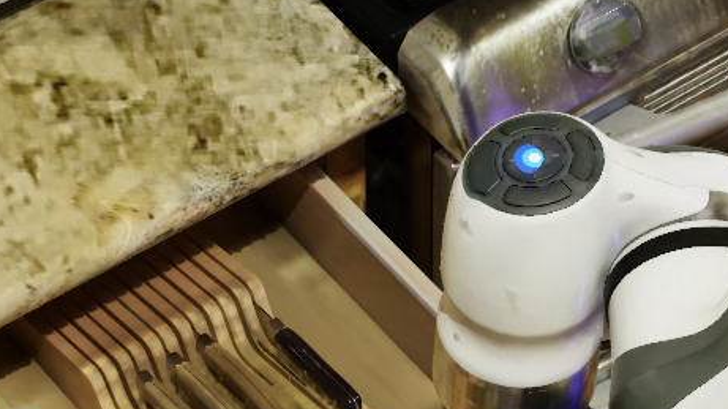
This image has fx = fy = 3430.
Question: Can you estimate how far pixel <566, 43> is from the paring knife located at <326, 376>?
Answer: 0.27 m

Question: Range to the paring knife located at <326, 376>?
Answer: 2.16 m

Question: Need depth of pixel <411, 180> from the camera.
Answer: 2.30 m

